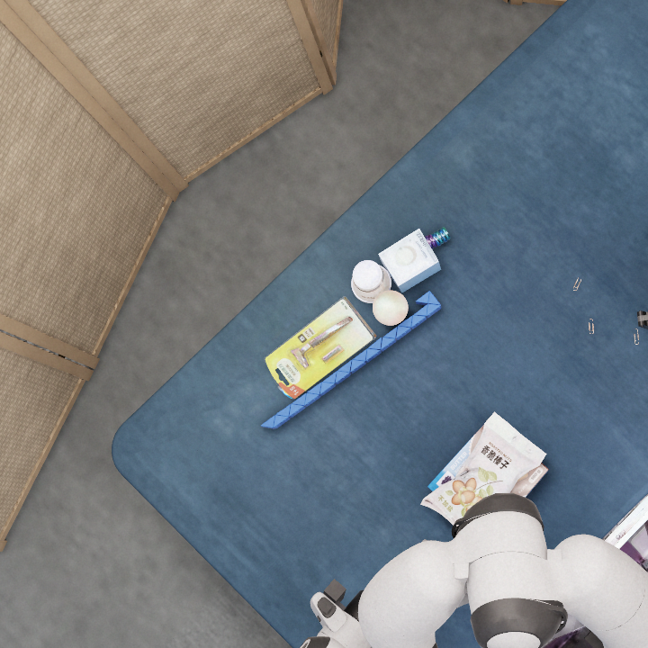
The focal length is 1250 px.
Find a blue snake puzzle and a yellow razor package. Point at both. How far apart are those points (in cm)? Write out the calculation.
Blue snake puzzle: pixel (288, 414), depth ≈ 222.4 cm
Yellow razor package: pixel (346, 340), depth ≈ 225.8 cm
Offset in the image plane ≈ 16.7 cm
Depth offset = 225.8 − 222.4 = 3.4 cm
Total distance = √(offset in the image plane² + depth offset²) = √(16.7² + 3.4²) = 17.0 cm
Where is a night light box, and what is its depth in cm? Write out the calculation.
Location: (400, 265)
Edges: (389, 273), (431, 248)
Span in pixels = √((431 − 389)² + (273 − 248)²) = 49 px
Physical span ≈ 8.6 cm
Depth = focal length × physical span ÷ span in pixels = 1250 × 8.6 ÷ 49 = 219.4 cm
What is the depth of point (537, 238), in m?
2.261
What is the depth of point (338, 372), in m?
2.228
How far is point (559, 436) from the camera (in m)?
2.197
